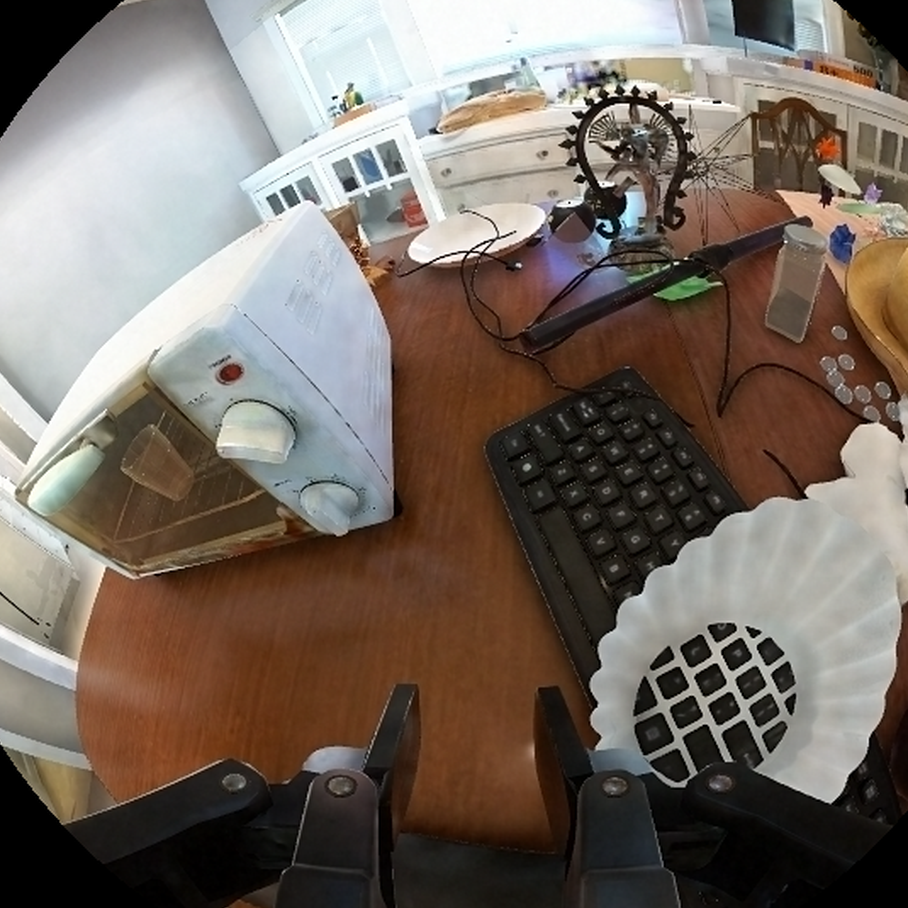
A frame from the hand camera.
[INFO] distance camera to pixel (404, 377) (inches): 15.8
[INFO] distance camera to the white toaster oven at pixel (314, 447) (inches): 8.0
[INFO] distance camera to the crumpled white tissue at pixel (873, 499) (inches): 6.4
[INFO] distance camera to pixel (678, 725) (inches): 5.7
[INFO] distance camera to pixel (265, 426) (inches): 7.0
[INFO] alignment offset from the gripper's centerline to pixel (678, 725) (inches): right: 4.0; down: 2.6
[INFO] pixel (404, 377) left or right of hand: left
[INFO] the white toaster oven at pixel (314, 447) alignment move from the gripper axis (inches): left: 3.5; up: 3.1
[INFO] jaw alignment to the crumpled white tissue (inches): right: 10.3; up: 1.6
